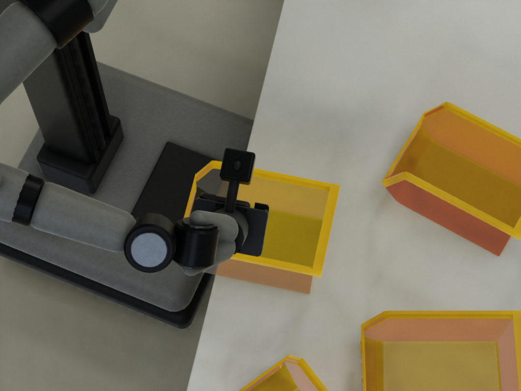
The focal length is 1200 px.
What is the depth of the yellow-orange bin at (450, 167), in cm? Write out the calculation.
Physical size ≈ 18.3 cm
Edges: (442, 226), (495, 126)
Size in the image = √((495 - 442)² + (226 - 126)²) = 113 px
Distance from the camera = focal length · physical size / size in the image = 1200 · 18.3 / 113 = 194.3 cm
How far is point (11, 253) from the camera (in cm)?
262.4
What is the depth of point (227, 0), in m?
3.003
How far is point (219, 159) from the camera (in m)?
2.609
